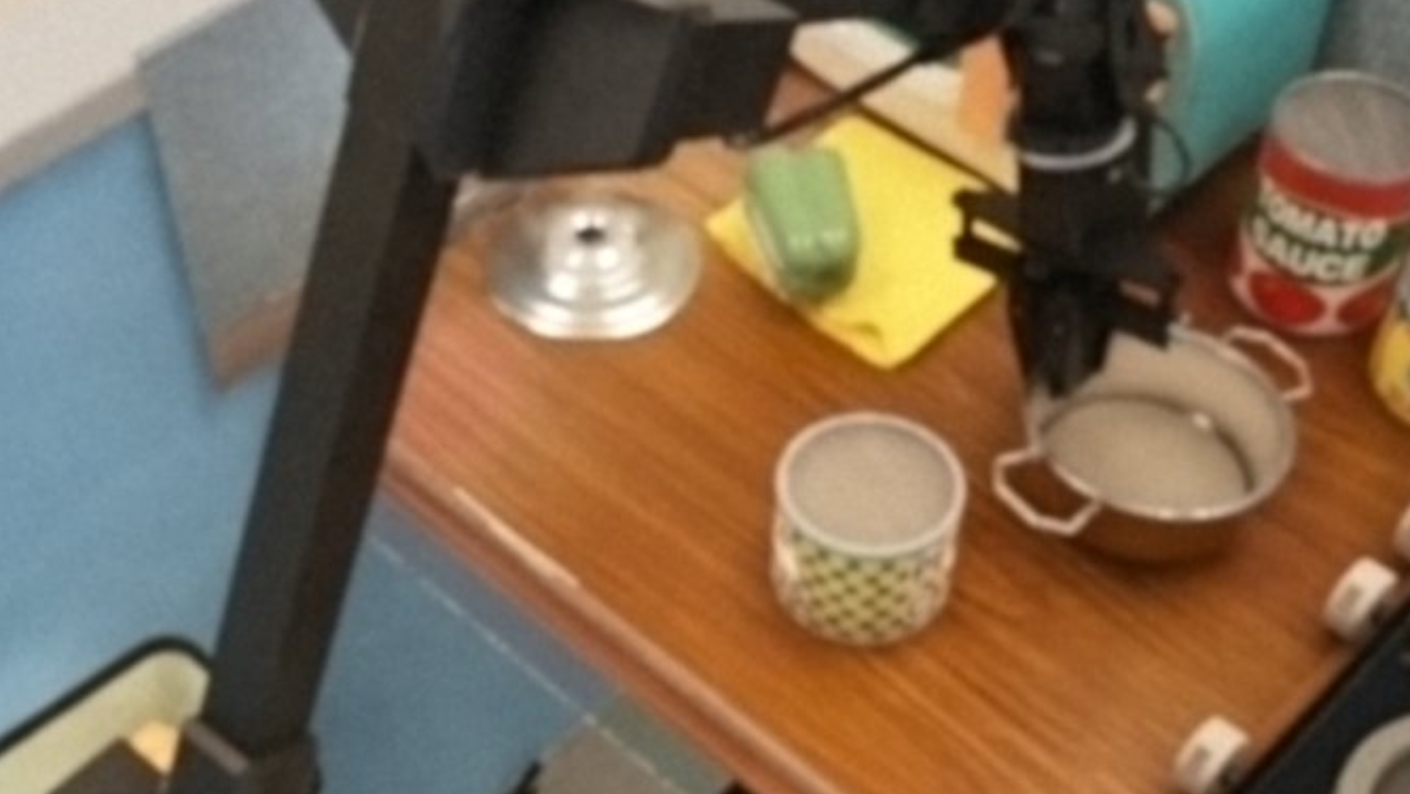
Set the gripper width for the tomato sauce can seen at (1290, 267): how wide is it (metres)? Round it. Use a full sentence.

The tomato sauce can seen at (1290, 267) is approximately 0.06 metres in width.

Need to know how long the tomato sauce can seen at (1290, 267) is before moving on. (in metres) Round it. Use a full sentence.

Based on the photo, the length of the tomato sauce can seen at (1290, 267) is estimated at 0.10 metres.

Test: the green pepper width greater than 0.089 metres?

No

What depth does the camera see the green pepper at (metres)? Round it. Use a full sentence.

The green pepper has a depth from the camera of 0.82 metres.

